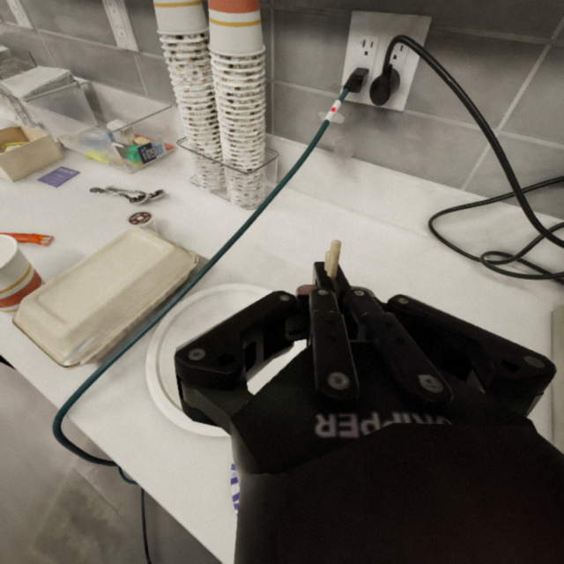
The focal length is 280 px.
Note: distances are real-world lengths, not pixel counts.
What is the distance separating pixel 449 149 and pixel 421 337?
1.548 feet

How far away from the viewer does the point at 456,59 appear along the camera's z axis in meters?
0.390

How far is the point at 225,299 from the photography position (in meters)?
0.452

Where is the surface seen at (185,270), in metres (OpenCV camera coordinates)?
(-0.153, -0.019, 0.442)

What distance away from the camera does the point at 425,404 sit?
0.244ft

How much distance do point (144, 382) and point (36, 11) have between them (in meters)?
1.069

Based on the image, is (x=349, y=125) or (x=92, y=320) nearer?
(x=92, y=320)

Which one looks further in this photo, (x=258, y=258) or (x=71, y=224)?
(x=71, y=224)

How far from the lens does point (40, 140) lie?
0.684 metres

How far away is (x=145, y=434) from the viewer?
336 millimetres

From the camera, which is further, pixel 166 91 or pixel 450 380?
pixel 166 91

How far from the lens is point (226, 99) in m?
0.464

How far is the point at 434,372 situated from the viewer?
0.081m

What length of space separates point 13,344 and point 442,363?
0.547 m

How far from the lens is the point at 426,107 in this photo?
44.4cm

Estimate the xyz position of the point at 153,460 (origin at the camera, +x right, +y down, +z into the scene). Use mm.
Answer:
(-148, 205, 320)

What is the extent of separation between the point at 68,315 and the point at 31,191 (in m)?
0.498
